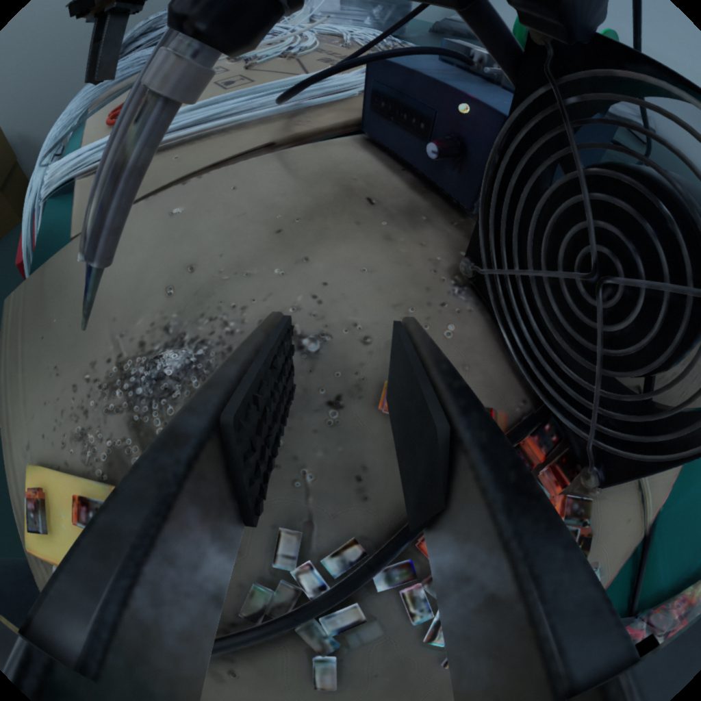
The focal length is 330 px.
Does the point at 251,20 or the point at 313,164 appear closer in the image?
the point at 251,20

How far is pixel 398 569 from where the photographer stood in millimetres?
88

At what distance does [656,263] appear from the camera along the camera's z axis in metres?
0.055

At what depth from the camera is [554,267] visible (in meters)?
0.092

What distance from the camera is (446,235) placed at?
0.162 metres

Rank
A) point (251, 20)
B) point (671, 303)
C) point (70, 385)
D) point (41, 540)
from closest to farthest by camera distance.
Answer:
point (251, 20), point (671, 303), point (41, 540), point (70, 385)

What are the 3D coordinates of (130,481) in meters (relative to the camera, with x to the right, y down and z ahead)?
(-0.023, 0.014, 0.027)

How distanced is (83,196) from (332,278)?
0.206 m

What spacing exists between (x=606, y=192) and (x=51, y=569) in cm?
24.2

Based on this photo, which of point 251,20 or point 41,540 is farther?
point 41,540

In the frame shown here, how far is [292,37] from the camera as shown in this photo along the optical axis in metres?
0.365

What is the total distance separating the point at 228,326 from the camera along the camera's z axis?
0.127 meters

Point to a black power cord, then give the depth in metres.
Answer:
(332, 594), 0.079 metres

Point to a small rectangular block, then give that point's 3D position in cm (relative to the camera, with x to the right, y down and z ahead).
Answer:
(418,615), at (2.2, 8.6, 8.0)

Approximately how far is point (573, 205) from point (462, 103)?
3.67 inches

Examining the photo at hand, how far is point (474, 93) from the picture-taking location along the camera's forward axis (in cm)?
11.9

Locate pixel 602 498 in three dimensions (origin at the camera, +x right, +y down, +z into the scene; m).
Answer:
(0.108, 0.064, 0.101)

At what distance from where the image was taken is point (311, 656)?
0.074 m

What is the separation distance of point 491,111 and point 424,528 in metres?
0.164
